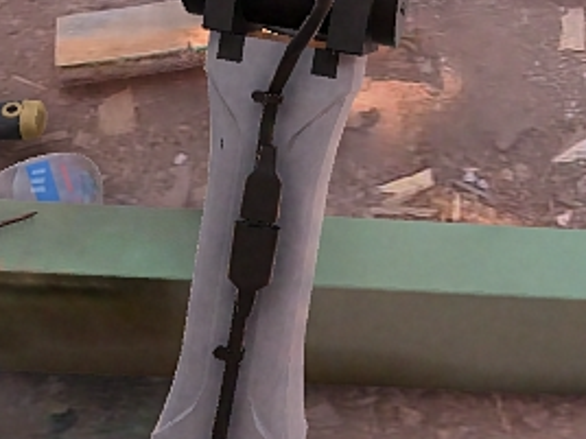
Query: Please report the distance between the lens and the point at (x=289, y=49).
(A) 230.9 cm
(B) 74.2 cm
(C) 130.9 cm
(D) 42.1 cm
Result: D
Query: Tell me if the small wooden plank near (x=79, y=51) is beyond 200 cm from the camera.
(A) No
(B) Yes
Result: A
Query: Looking at this photo, is the point at (x=346, y=25) or the point at (x=86, y=285) farther from where the picture was taken?
(A) the point at (x=86, y=285)
(B) the point at (x=346, y=25)
Result: A
Query: Work out whether the point at (x=241, y=370) or the point at (x=403, y=232) is the more distant one.
(A) the point at (x=403, y=232)
(B) the point at (x=241, y=370)
Result: A
Query: Give me the depth of the point at (x=108, y=12).
(A) 86.0 cm
(B) 44.7 cm
Result: A
Query: How far away from the viewer does the point at (x=20, y=123) sit?
(A) 40.0 cm
(B) 158.3 cm
(C) 79.6 cm
(D) 314.7 cm
Result: C
Query: How far does the point at (x=241, y=370) sit from the small wooden plank near (x=79, y=51)?
(A) 65.2 cm
(B) 43.1 cm
Result: B
